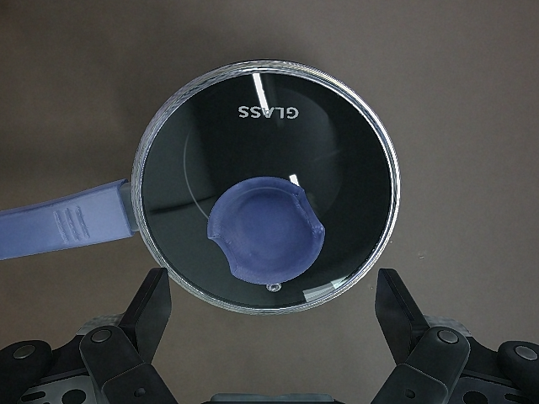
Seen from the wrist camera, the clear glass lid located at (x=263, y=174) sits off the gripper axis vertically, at 0.028 m up.
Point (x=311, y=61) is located 0.192 m from the end effector's fingertips.
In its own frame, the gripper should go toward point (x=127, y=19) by 0.110 m to the left and 0.121 m up.
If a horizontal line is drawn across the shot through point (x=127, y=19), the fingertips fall below it.
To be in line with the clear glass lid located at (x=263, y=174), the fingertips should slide 0.005 m to the left.
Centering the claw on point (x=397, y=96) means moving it 0.102 m to the right and 0.064 m up.
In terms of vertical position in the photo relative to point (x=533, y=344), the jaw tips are further up.
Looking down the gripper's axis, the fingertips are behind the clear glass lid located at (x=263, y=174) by 0.061 m.
